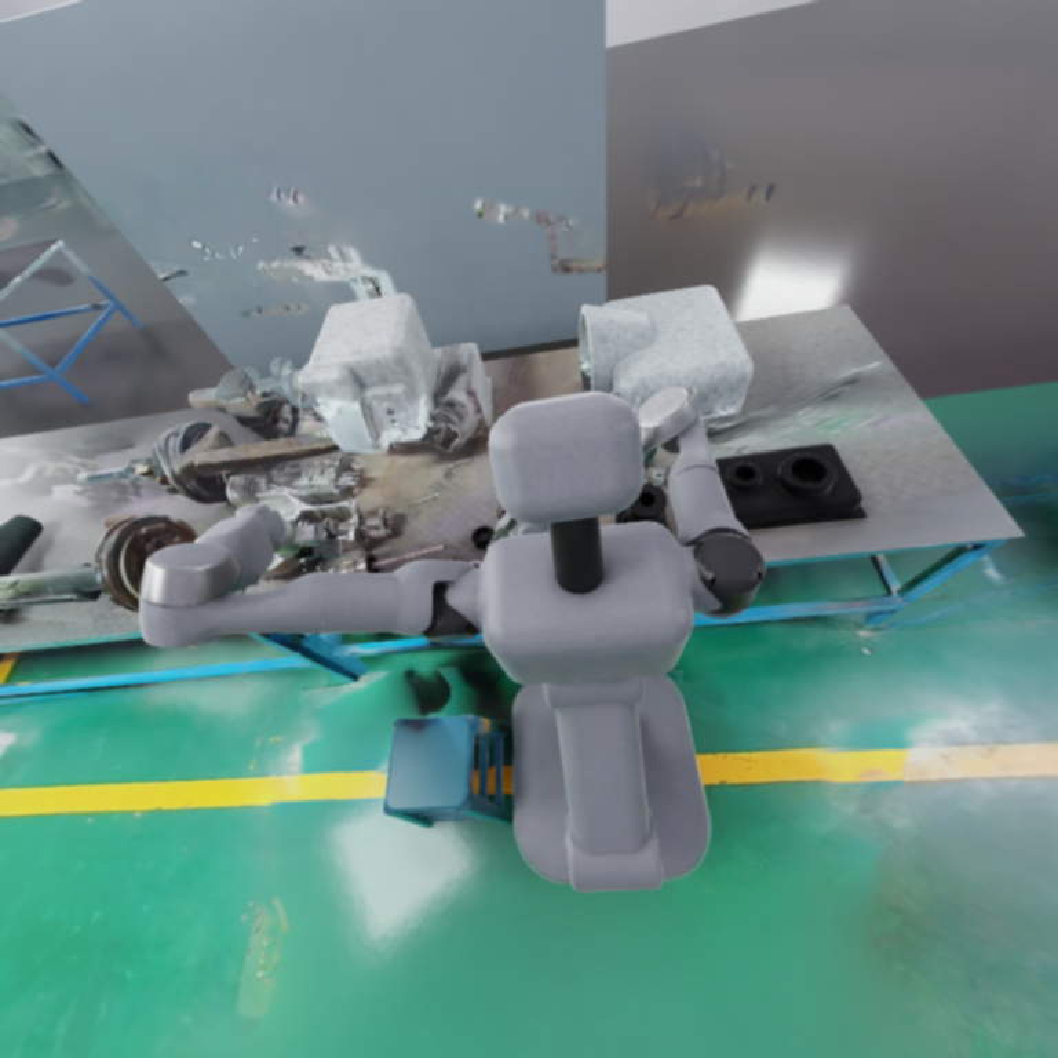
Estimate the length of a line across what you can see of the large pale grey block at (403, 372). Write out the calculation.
True size ~ 60.2 cm
Endpoints: (282, 376), (484, 370)
Size in pixels = sqrt((484 - 282)**2 + (376 - 370)**2) = 202 px
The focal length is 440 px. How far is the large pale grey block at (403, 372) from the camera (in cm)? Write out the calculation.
Depth = focal length * true size / size in pixels = 440 * 60.2 / 202 = 131.1 cm
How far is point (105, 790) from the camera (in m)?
1.78
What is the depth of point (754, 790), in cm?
146.4
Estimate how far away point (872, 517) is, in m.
1.14
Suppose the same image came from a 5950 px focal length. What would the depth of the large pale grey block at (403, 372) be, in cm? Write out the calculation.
Depth = focal length * true size / size in pixels = 5950 * 60.2 / 202 = 1773.2 cm
